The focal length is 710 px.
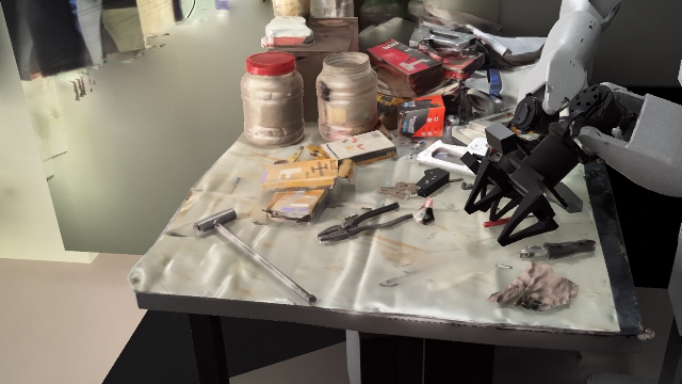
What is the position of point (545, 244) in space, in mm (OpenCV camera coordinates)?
(381, 98, 1323)

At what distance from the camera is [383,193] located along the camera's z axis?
1.562m

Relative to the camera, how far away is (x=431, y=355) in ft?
5.909

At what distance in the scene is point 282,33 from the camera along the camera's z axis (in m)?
1.907

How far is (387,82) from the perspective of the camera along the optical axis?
1.912 meters

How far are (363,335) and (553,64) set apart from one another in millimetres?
802

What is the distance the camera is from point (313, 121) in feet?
6.381

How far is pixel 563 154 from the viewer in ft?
3.122

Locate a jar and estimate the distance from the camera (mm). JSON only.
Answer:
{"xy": [263, 105], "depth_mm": 1752}

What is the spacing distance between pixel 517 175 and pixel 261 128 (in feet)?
3.099

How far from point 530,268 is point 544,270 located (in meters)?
0.025

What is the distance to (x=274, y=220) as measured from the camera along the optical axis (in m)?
1.476

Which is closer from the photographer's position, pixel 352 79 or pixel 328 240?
pixel 328 240

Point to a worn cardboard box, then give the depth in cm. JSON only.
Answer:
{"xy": [301, 208], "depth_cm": 146.7}

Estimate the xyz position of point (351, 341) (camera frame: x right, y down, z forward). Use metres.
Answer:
(0.029, 0.427, 2.020)

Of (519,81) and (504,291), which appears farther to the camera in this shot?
(519,81)

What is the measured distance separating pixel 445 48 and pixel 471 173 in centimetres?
47.8

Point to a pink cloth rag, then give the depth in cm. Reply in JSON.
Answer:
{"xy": [553, 293], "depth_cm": 121.9}

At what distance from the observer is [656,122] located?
936 mm

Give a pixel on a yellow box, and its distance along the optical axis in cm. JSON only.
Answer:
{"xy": [327, 175], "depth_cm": 153.2}

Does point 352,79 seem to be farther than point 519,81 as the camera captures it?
No
